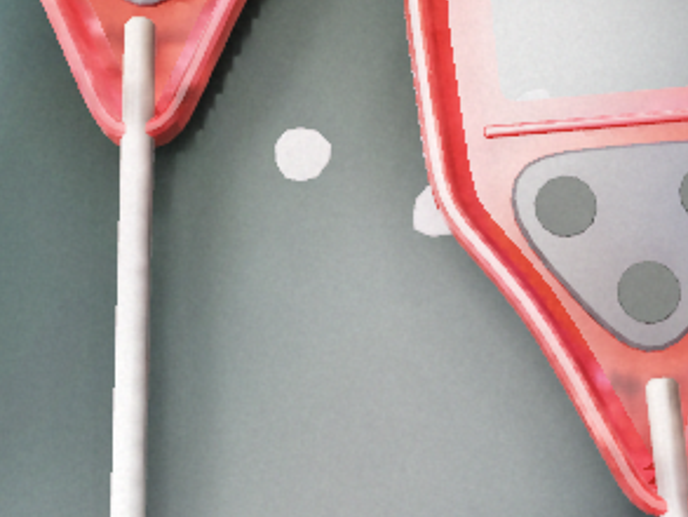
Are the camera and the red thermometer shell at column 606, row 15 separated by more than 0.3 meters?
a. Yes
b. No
b
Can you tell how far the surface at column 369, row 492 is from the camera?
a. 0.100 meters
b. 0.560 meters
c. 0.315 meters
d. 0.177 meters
d
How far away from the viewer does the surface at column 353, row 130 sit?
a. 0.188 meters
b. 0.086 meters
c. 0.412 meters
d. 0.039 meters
a
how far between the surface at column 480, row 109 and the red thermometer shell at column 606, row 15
0.017 meters
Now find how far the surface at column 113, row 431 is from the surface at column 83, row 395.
0.009 meters
